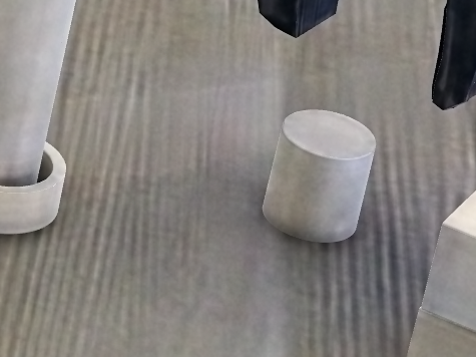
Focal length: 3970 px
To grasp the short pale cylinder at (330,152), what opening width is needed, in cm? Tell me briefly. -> Somewhere near 2.8 cm.
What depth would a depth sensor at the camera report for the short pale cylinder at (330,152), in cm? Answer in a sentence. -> That's 116.8 cm.
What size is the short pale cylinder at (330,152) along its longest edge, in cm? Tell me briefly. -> Approximately 4.0 cm.
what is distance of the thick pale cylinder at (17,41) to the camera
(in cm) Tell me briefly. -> Roughly 112.1 cm from the viewpoint.
